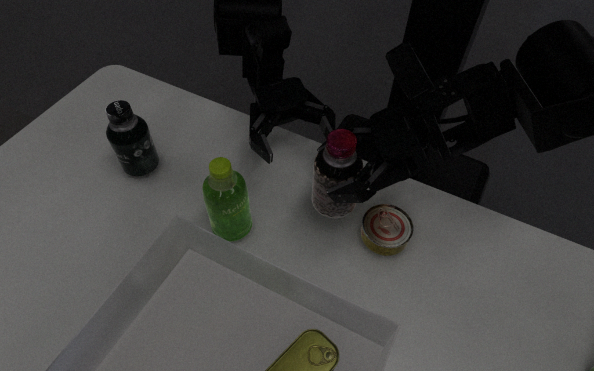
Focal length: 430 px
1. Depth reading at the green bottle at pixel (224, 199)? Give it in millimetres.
About 589 mm.
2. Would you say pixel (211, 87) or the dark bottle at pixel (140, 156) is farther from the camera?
Pixel (211, 87), it's more distant.
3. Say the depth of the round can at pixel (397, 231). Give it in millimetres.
657 mm, roughly.
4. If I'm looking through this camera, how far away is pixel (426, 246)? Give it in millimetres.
Estimated at 674 mm.
